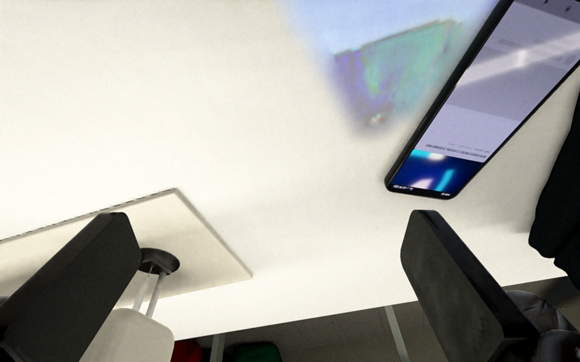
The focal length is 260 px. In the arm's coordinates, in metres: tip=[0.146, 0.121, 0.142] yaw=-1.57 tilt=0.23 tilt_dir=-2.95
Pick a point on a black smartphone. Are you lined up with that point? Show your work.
Black smartphone: at (545, 36)
Spot straight below the gripper: (273, 80)
Gap right in the picture ≈ 0.170 m
Gap up in the picture ≈ 0.029 m
Picture right, in the arm's axes = (cos(yaw), sin(yaw)) = (cos(-1.57), sin(-1.57)) = (0.001, -1.000)
Picture up, in the arm's axes = (-sin(yaw), cos(yaw)) = (1.000, 0.001)
Move = gap right × picture right + gap up × picture up = 0.170 × (0.001, -1.000) + 0.029 × (1.000, 0.001) = (0.029, -0.170) m
Goal = tip + move = (0.146, 0.121) + (0.029, -0.170) = (0.175, -0.049) m
Length of the move = √(0.029² + (-0.170)²) = 0.172 m
Lined up (within 0.02 m)? 0.172 ≥ 0.02, so no
